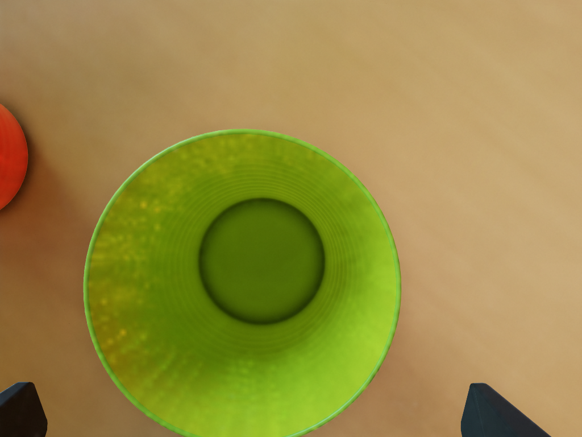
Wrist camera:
Query: What distance is the green plastic cup at column 300, row 251 from the camera at? Round it.
Result: around 0.19 m
Query: Out of point column 385, row 321 and point column 143, row 47, which is closer in?
Result: point column 385, row 321
Query: Measured from the camera, is point column 86, row 98 farther than point column 268, row 378? Write 1 for yes and 0 for no.
Result: 1
Query: Between the green plastic cup at column 300, row 251 and point column 236, row 318, what's the distance? Round it.
Result: around 0.04 m
Query: How far is point column 207, row 82 from me, looking through this camera? Round it.
Result: around 0.20 m
